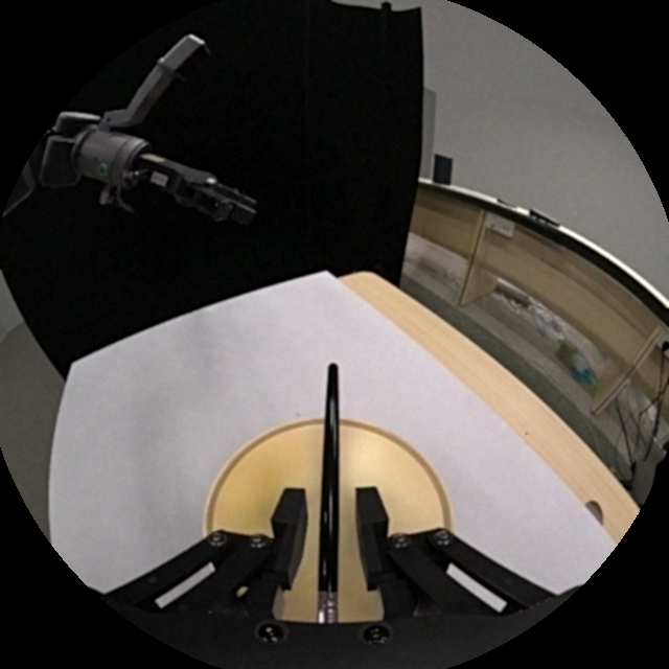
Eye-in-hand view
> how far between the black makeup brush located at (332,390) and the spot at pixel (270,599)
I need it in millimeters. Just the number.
85
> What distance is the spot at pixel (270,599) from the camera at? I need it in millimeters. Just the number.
26
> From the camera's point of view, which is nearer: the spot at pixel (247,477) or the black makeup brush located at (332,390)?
spot at pixel (247,477)
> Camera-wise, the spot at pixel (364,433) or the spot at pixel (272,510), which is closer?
spot at pixel (272,510)
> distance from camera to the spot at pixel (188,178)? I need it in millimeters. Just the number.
163
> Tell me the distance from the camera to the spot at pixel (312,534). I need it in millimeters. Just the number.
63
